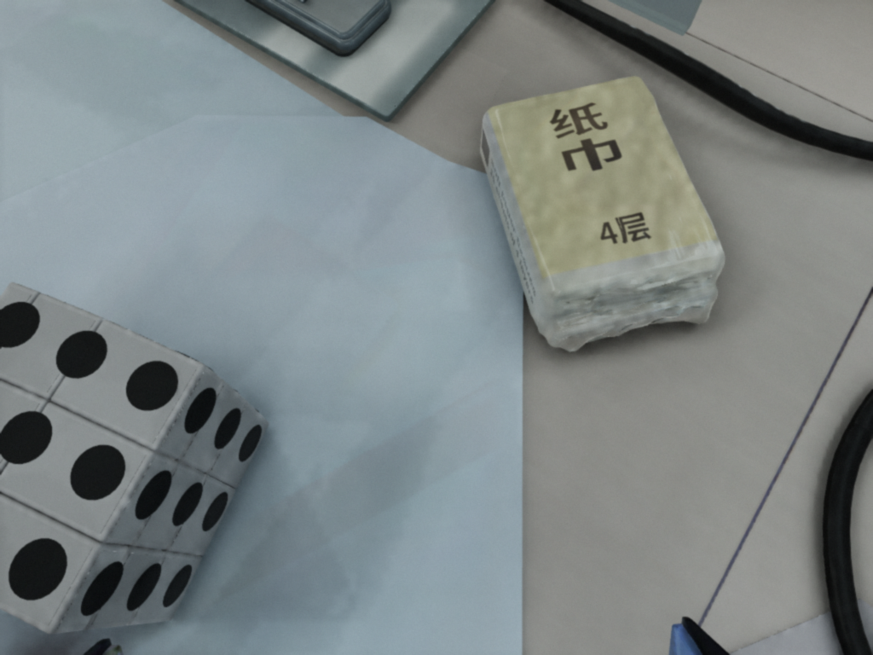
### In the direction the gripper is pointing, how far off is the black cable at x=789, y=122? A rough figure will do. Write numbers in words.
fifteen centimetres

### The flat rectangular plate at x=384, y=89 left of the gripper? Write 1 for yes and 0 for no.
1

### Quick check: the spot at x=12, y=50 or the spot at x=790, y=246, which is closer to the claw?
the spot at x=790, y=246

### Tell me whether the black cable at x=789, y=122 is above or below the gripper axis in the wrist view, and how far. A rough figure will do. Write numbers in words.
eight centimetres up

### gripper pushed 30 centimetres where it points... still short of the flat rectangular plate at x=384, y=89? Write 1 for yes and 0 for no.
0

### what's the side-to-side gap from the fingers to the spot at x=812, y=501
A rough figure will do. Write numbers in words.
twelve centimetres to the right

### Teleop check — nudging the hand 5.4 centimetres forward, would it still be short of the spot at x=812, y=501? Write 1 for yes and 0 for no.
1

